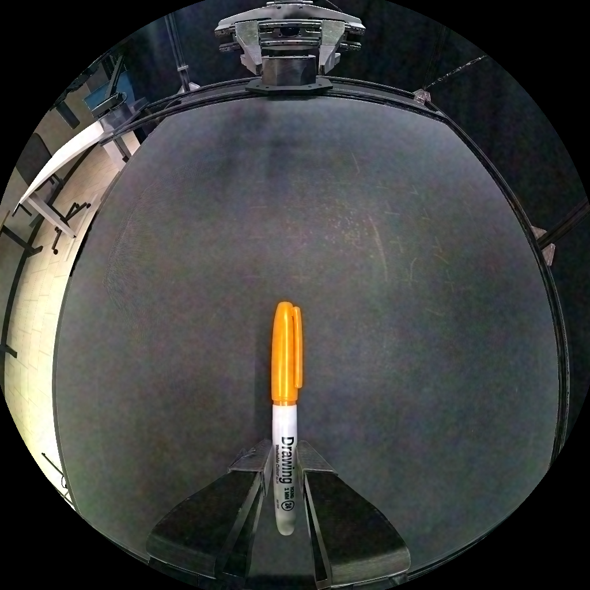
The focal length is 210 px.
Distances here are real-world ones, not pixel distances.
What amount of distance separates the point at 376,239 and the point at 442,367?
134 mm

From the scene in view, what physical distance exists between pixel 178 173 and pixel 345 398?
0.328 meters

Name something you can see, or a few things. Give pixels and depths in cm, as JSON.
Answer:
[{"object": "marker pen", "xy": [287, 496], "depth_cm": 7.2}, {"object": "orange pen cap", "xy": [287, 358], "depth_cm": 9.7}]

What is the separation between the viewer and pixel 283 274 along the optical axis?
17.6 cm

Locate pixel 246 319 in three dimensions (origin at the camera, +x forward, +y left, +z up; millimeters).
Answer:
(162, 38, -19)

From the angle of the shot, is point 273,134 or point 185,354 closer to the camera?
point 185,354

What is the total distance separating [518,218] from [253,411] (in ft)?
1.653

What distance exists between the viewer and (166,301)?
0.550 feet

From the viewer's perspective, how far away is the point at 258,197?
207 mm

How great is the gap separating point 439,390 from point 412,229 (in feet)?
0.530

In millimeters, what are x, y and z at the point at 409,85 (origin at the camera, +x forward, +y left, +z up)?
(367, -366, 670)

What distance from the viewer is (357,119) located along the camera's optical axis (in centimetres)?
28.7

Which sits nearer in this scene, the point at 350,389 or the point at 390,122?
the point at 350,389

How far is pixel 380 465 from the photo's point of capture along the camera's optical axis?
12.0 cm

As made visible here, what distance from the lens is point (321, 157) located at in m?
0.234

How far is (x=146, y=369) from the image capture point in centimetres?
14.6

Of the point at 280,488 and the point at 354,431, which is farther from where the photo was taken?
the point at 354,431

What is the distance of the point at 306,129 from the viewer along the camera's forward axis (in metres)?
0.263
